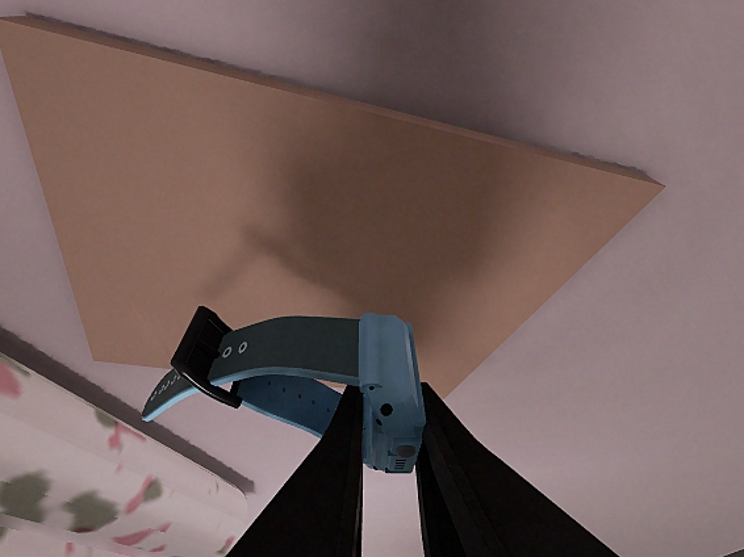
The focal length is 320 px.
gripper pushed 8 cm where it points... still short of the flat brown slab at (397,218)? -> no
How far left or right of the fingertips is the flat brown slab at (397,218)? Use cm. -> right by 0.7
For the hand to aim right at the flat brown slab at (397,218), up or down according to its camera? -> up
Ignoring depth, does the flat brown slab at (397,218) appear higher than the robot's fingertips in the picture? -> yes
